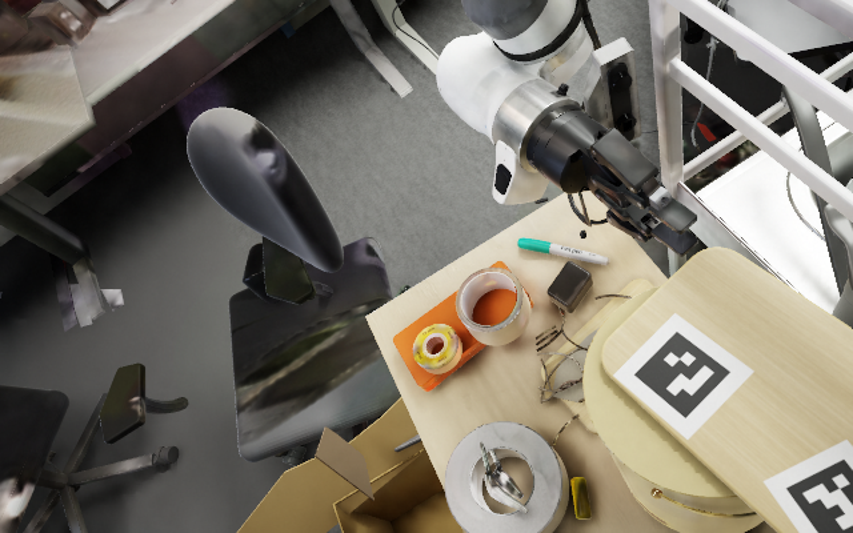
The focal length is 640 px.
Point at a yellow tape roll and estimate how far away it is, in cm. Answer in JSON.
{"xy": [445, 335], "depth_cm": 86.9}
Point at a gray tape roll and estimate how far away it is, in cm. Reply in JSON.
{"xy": [512, 435], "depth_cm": 77.9}
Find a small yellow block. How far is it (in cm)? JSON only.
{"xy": [584, 512], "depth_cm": 73.9}
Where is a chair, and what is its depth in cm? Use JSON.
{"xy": [285, 304], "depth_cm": 166.0}
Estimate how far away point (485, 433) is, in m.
0.792
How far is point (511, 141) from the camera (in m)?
0.660
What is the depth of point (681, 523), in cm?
63.4
